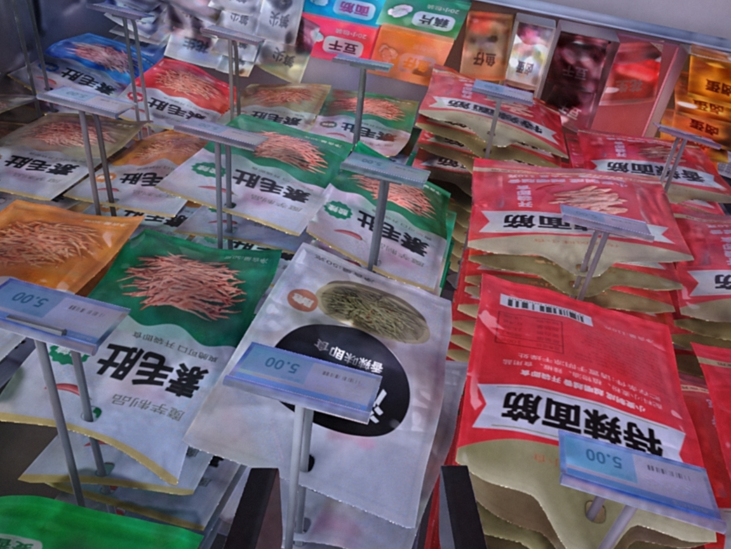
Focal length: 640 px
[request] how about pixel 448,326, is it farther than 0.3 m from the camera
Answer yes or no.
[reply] Yes.
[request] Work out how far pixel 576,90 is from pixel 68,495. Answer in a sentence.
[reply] A string stretched from pixel 576,90 to pixel 68,495 would measure 1.069 m.
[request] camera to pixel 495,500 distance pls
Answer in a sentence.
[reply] Measured from the camera, pixel 495,500 is 0.434 m away.
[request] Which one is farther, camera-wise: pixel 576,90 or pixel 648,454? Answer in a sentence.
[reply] Checking pixel 576,90 against pixel 648,454, the farther from the camera turns out to be pixel 576,90.
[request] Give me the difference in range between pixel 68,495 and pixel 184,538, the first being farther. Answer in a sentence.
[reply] The distance from the camera to pixel 68,495 exceeds that to pixel 184,538 by 0.157 m.
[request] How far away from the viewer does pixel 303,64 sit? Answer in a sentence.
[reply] The range from the camera to pixel 303,64 is 1.238 m.
